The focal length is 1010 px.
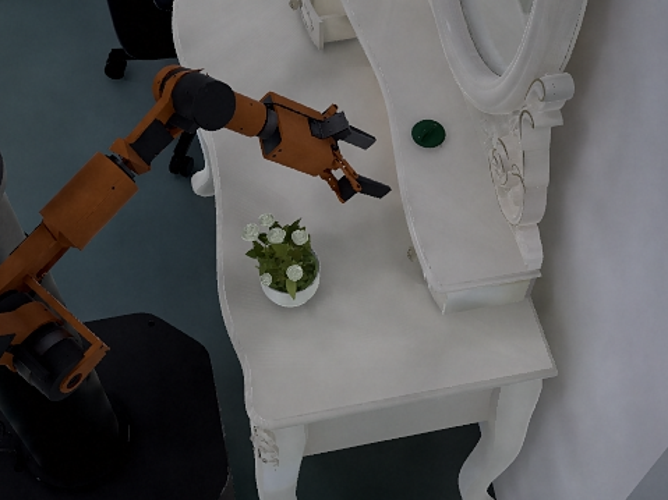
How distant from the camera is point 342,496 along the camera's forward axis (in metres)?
2.16

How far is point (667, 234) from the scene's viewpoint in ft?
3.69

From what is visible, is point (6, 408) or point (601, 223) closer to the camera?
point (601, 223)

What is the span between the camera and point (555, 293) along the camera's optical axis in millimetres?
1566

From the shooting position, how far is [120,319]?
6.335 feet

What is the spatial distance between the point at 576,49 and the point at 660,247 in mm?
332

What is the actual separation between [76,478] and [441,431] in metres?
0.84

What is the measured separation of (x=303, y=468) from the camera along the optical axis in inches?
86.41

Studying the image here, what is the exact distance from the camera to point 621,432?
1.34 m

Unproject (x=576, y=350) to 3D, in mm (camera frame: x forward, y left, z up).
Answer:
(1495, -356, -147)

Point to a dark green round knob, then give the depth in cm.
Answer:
(428, 134), 159.0 cm

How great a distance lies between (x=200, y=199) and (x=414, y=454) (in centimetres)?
85.0

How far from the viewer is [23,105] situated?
272.6cm

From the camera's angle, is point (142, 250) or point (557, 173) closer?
point (557, 173)

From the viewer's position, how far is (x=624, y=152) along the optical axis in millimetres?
1223

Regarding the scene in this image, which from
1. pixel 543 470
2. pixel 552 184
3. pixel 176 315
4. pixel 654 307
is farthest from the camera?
pixel 176 315

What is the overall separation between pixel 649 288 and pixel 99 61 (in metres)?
2.00

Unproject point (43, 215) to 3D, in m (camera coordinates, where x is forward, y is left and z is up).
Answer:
(1.038, 0.300, 0.036)

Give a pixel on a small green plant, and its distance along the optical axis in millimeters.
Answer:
[290, 261], 1459 millimeters
